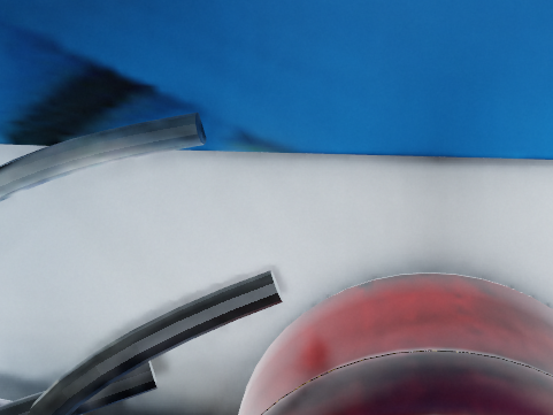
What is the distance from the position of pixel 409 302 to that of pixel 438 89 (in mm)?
25

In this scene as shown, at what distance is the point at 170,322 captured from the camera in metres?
0.117

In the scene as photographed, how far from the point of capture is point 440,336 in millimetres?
102

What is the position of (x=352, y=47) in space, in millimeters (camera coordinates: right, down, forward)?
(9, -18, 105)

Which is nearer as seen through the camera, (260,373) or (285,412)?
(285,412)

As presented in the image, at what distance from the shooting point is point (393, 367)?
95 mm

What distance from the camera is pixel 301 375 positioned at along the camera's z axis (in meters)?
0.106

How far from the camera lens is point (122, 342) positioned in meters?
0.117

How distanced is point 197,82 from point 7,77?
23 millimetres

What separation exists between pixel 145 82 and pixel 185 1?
0.011 metres

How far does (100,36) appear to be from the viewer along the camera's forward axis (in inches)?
4.29

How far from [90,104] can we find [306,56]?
27 mm

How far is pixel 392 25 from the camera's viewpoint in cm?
10.4

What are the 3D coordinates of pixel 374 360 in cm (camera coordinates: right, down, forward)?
(1.0, 1.6, 9.8)

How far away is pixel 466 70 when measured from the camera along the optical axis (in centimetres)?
10.4

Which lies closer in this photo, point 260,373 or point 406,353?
point 406,353
